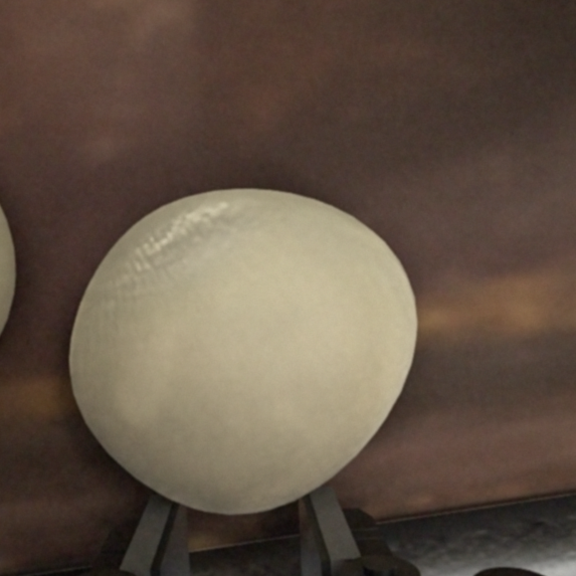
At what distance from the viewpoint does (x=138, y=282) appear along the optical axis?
0.118 metres

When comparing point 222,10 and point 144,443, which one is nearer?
point 144,443

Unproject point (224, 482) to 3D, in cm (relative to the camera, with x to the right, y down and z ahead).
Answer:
(-1.1, 3.4, 12.4)

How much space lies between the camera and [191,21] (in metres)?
0.153

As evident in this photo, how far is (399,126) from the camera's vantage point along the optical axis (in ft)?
0.516

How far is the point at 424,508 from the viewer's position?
16.0cm

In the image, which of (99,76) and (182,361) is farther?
(99,76)

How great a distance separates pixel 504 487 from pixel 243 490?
67 millimetres

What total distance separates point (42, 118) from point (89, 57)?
0.017m

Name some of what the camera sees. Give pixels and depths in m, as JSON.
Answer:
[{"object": "cream dough ball", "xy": [299, 302], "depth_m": 0.118}]

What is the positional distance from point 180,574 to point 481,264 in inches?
3.59

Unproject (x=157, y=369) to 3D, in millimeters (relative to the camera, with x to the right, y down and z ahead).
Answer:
(-22, 13, 116)

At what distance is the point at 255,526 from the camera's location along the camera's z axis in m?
0.157

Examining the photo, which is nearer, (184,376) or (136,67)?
(184,376)

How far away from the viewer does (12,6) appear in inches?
5.92

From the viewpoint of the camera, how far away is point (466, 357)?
160 mm

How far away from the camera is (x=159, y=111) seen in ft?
0.503
